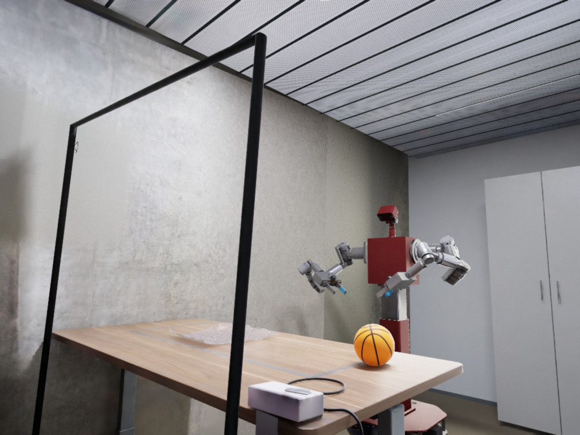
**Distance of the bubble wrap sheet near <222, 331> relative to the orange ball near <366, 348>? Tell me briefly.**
I get 0.80 metres.

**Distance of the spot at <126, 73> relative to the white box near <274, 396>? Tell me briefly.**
I get 1.89 metres.

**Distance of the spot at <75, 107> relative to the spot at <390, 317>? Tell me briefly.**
I get 2.05 metres.

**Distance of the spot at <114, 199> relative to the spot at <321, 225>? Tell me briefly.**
I get 1.63 metres.

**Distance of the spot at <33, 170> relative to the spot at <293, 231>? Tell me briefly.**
I get 1.66 metres.

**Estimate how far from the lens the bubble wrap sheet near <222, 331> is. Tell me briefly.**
I'd estimate 1.71 metres.

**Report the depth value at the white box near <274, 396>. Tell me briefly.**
0.73 metres.

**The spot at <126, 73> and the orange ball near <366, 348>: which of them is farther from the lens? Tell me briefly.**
The more distant is the spot at <126, 73>.

